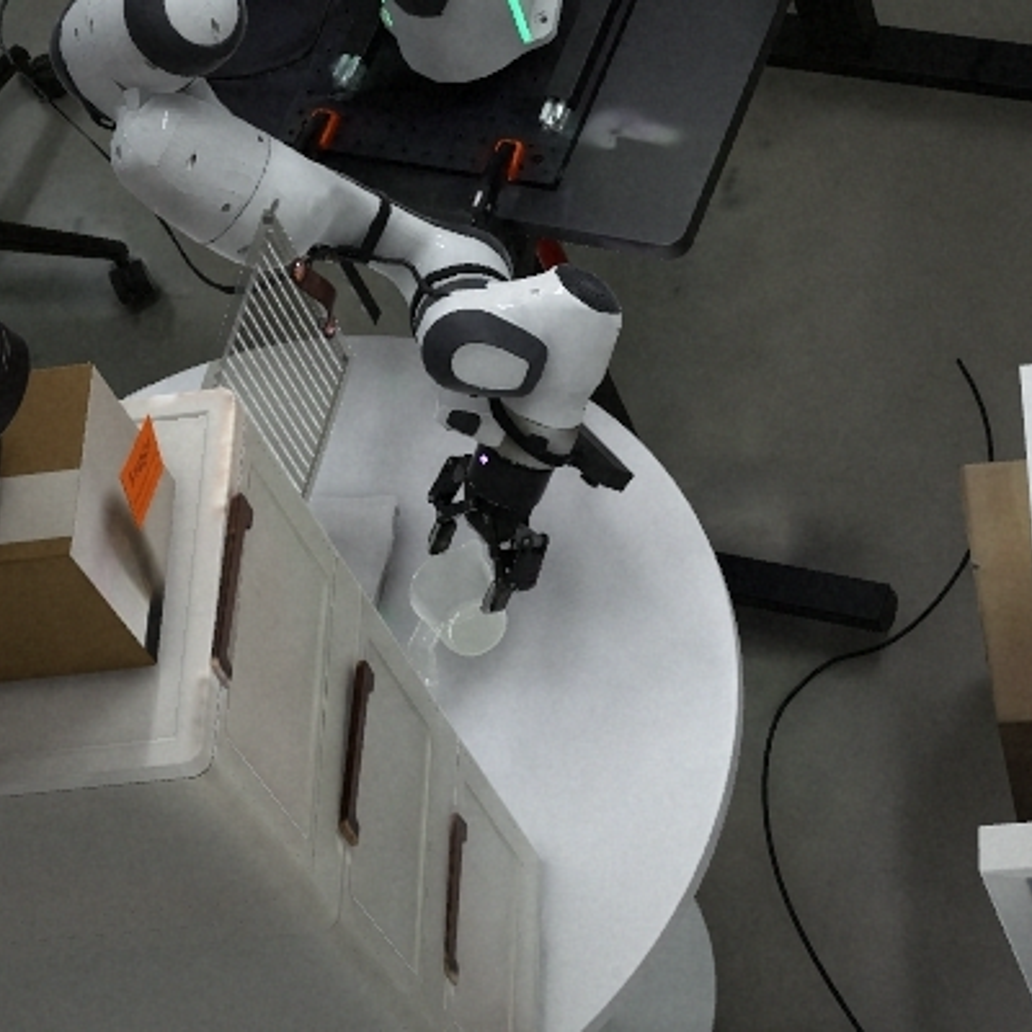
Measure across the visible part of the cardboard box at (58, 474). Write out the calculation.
Actual size ≈ 21.3 cm
Edges: (58, 366), (58, 675)
Size in the image = 675 − 366 = 309 px
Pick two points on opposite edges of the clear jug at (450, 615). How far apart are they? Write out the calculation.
Actual size ≈ 9.9 cm
Edges: (429, 560), (466, 655)
Size in the image = √((466 − 429)² + (655 − 560)²) = 102 px
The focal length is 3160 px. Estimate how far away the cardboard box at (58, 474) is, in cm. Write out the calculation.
Distance from the camera = focal length × actual size / size in the image = 3160 × 21.3 / 309 = 217.8 cm
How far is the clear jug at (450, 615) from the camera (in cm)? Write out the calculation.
Distance from the camera = focal length × actual size / size in the image = 3160 × 9.9 / 102 = 306.7 cm
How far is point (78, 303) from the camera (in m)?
4.350
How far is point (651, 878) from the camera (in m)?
2.899
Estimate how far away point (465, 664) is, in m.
3.054
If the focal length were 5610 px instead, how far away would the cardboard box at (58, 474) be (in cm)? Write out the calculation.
Distance from the camera = focal length × actual size / size in the image = 5610 × 21.3 / 309 = 386.7 cm
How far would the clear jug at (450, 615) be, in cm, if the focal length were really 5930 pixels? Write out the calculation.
Distance from the camera = focal length × actual size / size in the image = 5930 × 9.9 / 102 = 575.6 cm
